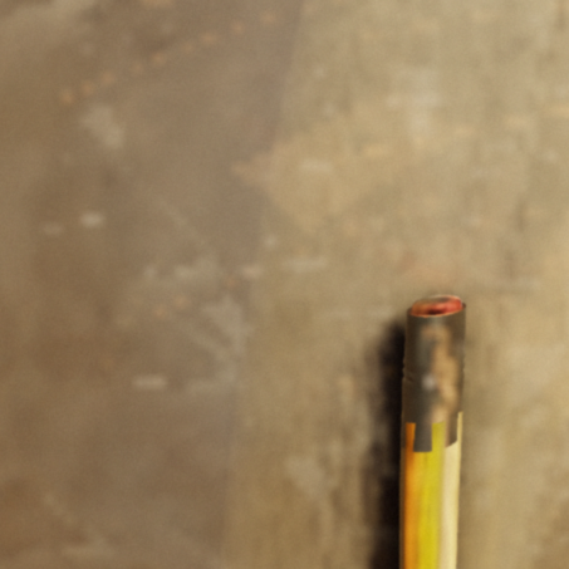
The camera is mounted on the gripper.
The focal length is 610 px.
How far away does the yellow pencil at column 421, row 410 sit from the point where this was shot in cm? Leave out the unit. 7.0
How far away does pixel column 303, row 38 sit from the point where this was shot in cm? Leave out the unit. 8.0
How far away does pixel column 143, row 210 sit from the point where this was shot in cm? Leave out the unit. 8.4
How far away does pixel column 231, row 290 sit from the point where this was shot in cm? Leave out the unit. 8.2
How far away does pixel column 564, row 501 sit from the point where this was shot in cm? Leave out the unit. 7.3
